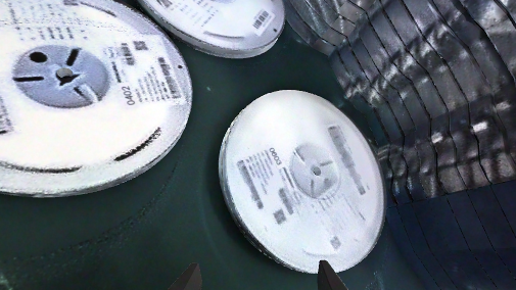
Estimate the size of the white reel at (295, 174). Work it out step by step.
True size ≈ 17.2 cm
Edges: (238, 117), (371, 250)
Apparent size = √((371 − 238)² + (250 − 117)²) = 188 px
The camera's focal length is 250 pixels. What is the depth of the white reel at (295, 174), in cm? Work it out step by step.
Distance from the camera = focal length × true size ÷ apparent size = 250 × 17.2 ÷ 188 = 22.9 cm
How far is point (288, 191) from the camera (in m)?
0.216
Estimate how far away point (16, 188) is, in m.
0.148
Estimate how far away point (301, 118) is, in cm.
25.1
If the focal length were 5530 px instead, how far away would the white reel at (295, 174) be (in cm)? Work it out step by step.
Distance from the camera = focal length × true size ÷ apparent size = 5530 × 17.2 ÷ 188 = 505.9 cm
